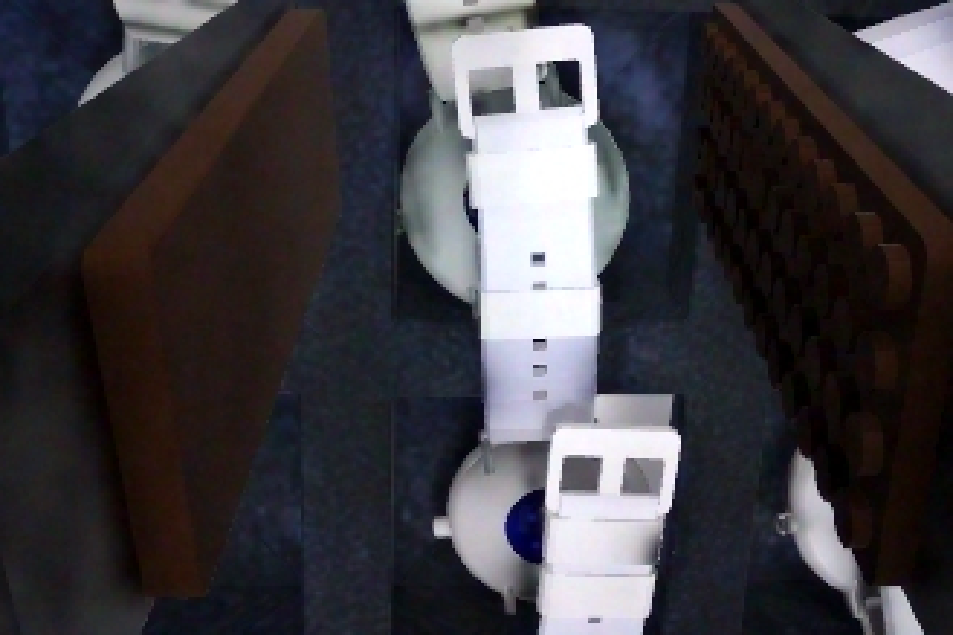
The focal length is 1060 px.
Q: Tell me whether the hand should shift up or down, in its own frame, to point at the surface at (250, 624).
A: down
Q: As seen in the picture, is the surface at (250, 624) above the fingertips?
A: nope
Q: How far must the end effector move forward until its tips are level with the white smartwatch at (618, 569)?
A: 7.0 centimetres
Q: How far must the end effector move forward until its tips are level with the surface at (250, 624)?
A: 8.2 centimetres
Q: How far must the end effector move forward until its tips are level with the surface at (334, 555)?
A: 7.8 centimetres
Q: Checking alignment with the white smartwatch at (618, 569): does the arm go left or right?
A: right
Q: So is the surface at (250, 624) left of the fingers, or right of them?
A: left
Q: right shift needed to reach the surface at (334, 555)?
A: nope
